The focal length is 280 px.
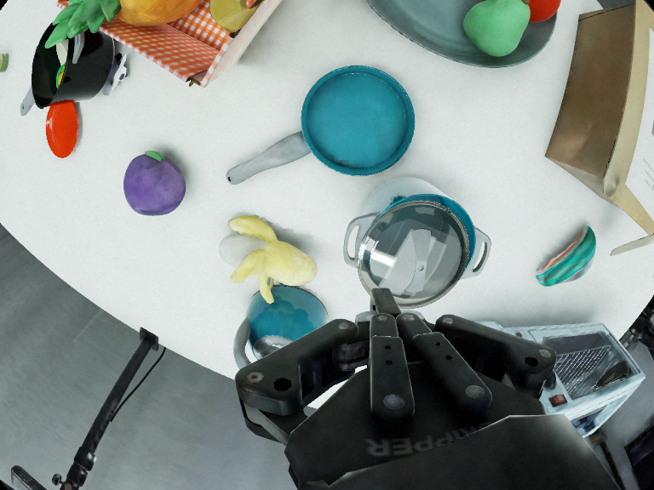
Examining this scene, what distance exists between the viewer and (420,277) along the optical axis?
24.1 centimetres

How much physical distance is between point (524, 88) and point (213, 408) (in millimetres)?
1135

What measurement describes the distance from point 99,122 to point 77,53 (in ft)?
0.426

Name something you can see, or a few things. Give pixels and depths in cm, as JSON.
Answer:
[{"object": "yellow banana plush", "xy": [255, 247], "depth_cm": 30.0}, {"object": "watermelon slice toy", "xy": [577, 260], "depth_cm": 28.1}, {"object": "purple plum plush", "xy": [157, 185], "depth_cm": 25.8}, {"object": "teal frying pan", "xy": [350, 133], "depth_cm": 27.8}]

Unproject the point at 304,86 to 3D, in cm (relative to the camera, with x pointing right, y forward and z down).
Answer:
(-2.4, 25.9, -16.7)

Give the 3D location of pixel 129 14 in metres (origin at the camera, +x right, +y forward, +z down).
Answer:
(-0.183, 0.146, -0.215)

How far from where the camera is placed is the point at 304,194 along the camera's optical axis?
0.315m

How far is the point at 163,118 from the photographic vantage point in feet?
0.900

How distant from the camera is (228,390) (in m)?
0.884

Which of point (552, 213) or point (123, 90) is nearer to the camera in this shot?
point (123, 90)

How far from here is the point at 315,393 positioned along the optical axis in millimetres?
103

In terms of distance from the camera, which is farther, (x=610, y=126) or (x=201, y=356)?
(x=201, y=356)

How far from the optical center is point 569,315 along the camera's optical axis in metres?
0.392

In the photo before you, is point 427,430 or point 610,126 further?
point 610,126

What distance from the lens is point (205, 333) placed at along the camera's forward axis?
1.417 ft

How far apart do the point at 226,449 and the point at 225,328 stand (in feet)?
2.000

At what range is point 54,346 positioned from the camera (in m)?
0.623

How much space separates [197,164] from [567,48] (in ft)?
1.672
